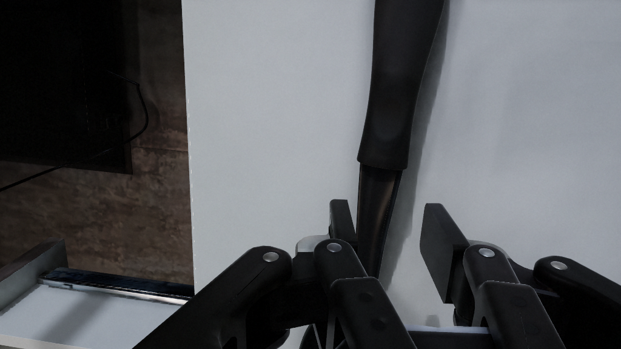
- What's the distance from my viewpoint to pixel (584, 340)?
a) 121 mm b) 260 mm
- a
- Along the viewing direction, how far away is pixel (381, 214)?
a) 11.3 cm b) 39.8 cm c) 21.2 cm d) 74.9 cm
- c
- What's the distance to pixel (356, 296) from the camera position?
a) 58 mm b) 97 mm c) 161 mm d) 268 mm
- b
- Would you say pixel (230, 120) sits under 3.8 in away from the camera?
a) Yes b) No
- b
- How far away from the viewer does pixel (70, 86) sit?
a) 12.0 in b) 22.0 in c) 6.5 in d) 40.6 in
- d
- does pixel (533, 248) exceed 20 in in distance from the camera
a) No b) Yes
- a
